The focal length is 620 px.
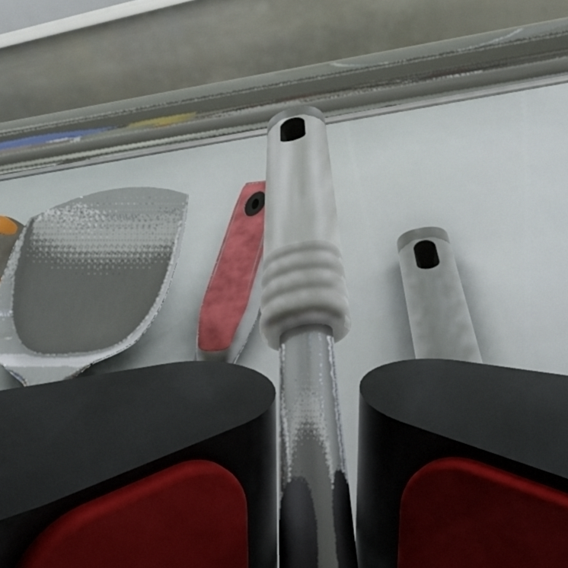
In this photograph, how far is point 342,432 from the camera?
0.11m

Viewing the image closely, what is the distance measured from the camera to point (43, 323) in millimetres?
272

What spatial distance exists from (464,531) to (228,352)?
16.1cm

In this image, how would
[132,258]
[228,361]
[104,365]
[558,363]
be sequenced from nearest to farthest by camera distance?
1. [558,363]
2. [228,361]
3. [104,365]
4. [132,258]

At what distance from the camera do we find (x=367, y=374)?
3.70 inches

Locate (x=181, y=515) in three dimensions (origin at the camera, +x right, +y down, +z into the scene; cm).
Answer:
(-1.2, 2.7, 7.1)

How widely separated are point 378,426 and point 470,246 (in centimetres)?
18.0

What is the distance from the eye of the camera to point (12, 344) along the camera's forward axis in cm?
26.8

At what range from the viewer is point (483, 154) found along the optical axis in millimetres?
295

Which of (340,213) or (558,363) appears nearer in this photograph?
(558,363)

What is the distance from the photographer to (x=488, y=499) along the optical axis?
0.07 m

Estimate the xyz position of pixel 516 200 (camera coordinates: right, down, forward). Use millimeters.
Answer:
(99, -35, 262)

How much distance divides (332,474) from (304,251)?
2.26 inches

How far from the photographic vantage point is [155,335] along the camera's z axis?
0.842 ft

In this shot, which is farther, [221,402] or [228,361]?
[228,361]

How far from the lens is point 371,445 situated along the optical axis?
3.33 inches

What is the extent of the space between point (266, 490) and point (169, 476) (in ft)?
0.06
